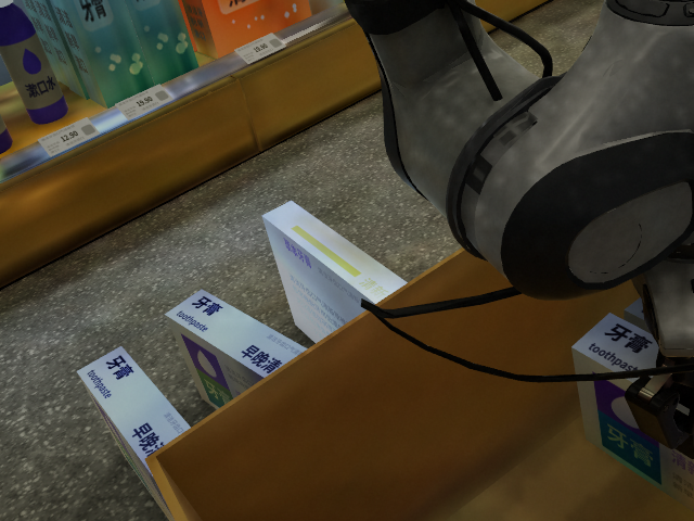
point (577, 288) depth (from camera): 0.398 meters
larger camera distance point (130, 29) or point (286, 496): point (130, 29)
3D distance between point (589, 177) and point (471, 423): 0.354 meters
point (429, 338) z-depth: 0.606 meters
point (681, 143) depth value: 0.381 meters
